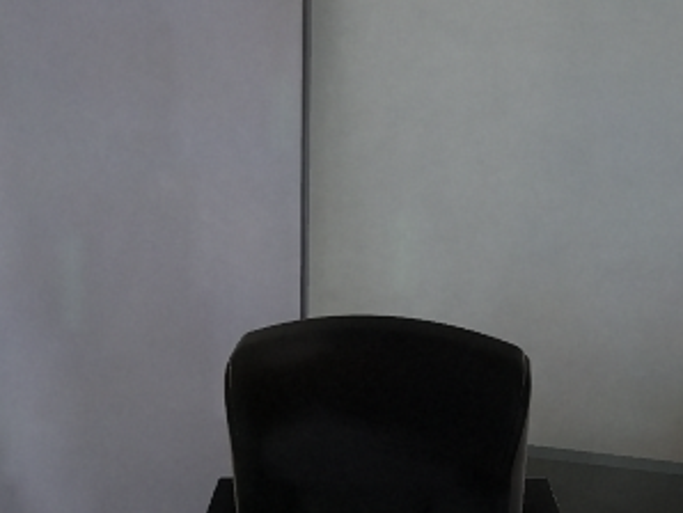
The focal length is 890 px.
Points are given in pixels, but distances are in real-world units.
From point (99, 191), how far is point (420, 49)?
0.791 ft

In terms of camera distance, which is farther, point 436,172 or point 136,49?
point 436,172

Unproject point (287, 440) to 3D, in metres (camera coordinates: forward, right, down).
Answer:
(0.138, -0.008, 0.029)

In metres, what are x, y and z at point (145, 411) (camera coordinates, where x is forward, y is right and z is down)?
(0.688, -0.150, 0.119)

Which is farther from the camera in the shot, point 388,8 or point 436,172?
point 436,172

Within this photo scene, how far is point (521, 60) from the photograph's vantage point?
583 millimetres

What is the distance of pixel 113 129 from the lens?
61.1 centimetres

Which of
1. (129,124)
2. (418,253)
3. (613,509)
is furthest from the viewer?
(418,253)

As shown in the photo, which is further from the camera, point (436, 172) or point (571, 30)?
point (436, 172)

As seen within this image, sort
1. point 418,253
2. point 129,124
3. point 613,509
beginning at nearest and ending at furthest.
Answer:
point 613,509, point 129,124, point 418,253

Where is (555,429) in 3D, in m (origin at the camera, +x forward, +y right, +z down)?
(0.707, 0.172, 0.139)

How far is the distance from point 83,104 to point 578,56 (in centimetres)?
32.8

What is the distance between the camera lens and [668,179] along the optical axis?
59.6 cm

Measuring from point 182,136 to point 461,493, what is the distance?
1.624 ft

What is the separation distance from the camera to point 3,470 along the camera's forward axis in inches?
29.23

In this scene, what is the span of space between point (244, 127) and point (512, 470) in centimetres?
47.7

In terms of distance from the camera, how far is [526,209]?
629 mm

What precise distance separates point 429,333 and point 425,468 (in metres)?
0.021

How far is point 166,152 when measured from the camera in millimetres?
608

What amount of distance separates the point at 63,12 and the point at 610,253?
0.404m

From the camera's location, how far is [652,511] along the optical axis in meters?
0.553

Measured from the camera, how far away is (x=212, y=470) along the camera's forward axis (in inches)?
27.34

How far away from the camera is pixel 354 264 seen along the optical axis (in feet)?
2.235
